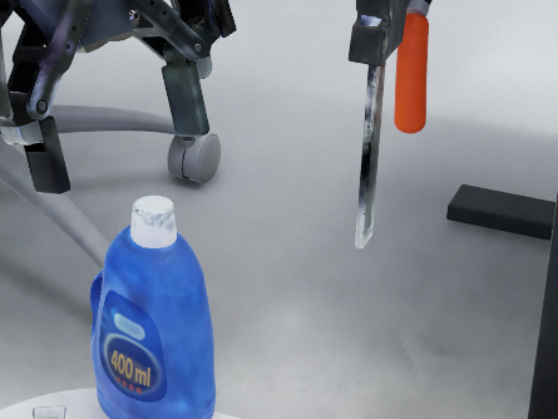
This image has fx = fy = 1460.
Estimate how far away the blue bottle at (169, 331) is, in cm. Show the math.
Real span ~ 6.5 cm
Edge pixels: (91, 334), (212, 330)
Apparent span = sqrt((212 - 91)**2 + (334 - 330)**2) = 121 px
Depth = focal length * real span / apparent span = 1460 * 6.5 / 121 = 78.4 cm
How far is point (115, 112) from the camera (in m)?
1.858
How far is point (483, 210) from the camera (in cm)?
183.5
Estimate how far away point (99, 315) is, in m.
0.748
